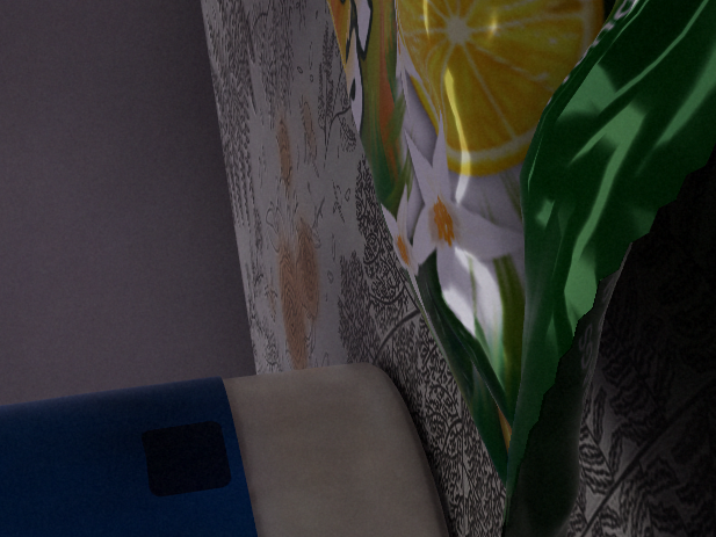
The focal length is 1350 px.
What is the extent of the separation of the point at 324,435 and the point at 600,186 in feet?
0.567

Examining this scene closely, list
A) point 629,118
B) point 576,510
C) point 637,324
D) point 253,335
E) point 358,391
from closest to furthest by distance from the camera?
1. point 629,118
2. point 637,324
3. point 576,510
4. point 358,391
5. point 253,335

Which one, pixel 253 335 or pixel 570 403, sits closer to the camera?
pixel 570 403

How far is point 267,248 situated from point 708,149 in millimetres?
369

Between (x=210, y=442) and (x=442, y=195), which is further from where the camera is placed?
(x=210, y=442)

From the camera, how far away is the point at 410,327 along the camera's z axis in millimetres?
285

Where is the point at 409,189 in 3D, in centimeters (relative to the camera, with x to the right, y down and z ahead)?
(0.6, -0.9, 16.3)

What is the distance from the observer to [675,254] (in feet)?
0.512

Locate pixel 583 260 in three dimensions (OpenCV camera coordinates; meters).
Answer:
(0.019, -0.001, 0.116)

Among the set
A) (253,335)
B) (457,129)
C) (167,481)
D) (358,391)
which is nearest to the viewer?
(457,129)

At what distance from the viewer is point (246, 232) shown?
52.5 centimetres

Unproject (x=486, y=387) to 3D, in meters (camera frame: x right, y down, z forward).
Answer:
(0.015, 0.014, 0.161)

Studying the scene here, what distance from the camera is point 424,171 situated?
153 mm

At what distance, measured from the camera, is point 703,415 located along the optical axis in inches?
6.09

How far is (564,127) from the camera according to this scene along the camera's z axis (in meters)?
0.117

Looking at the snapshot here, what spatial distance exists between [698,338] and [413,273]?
0.034 metres

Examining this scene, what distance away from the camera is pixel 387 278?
0.300m

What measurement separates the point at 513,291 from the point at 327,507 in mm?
135

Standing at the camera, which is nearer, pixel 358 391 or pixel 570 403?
pixel 570 403

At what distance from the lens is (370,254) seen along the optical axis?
313mm

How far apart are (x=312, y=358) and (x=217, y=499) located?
0.478 feet

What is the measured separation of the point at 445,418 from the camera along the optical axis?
0.266 m

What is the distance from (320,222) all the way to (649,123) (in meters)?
0.258
